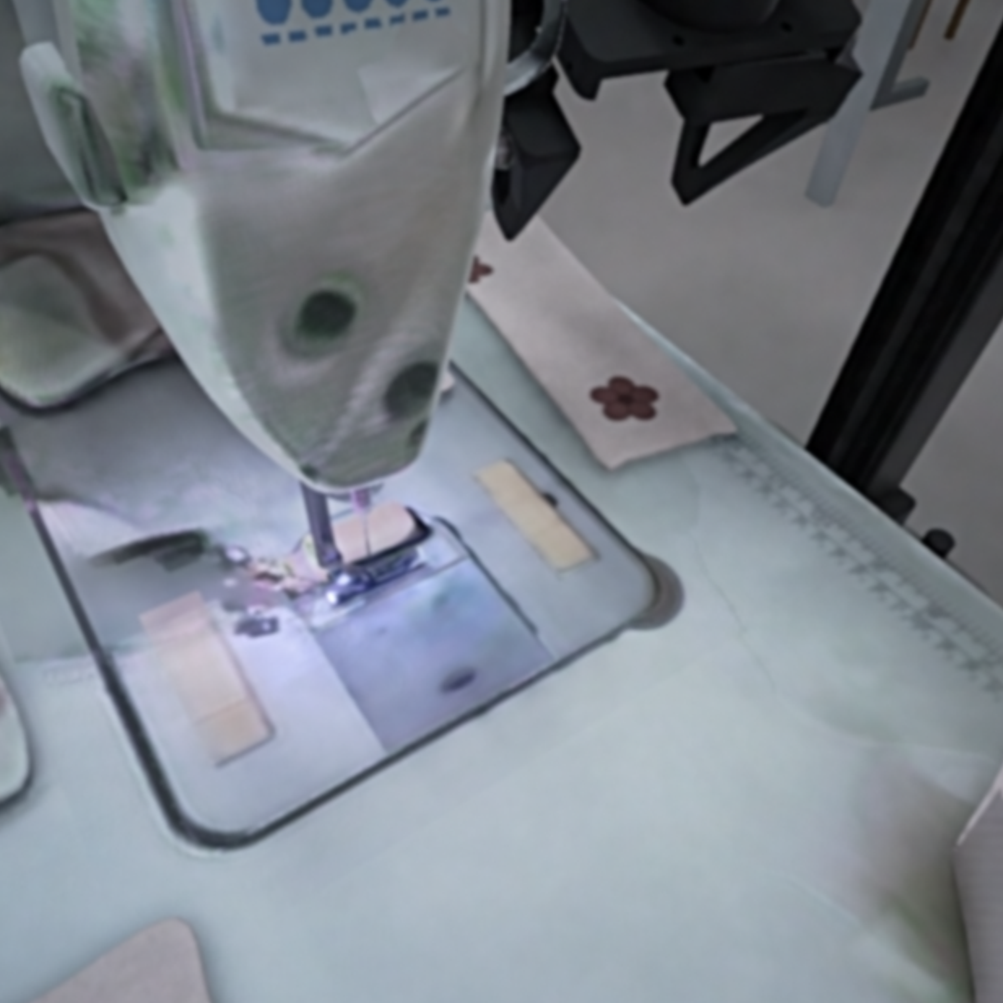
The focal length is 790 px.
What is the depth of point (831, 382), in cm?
165.4
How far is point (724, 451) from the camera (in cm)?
33.5
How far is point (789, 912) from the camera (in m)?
0.221
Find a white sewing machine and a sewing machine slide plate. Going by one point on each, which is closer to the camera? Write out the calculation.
White sewing machine: at (322, 212), depth ≈ 15.1 cm
Sewing machine slide plate: at (460, 649), depth ≈ 26.6 cm
Comparison: 15.1 < 26.6
Answer: white sewing machine
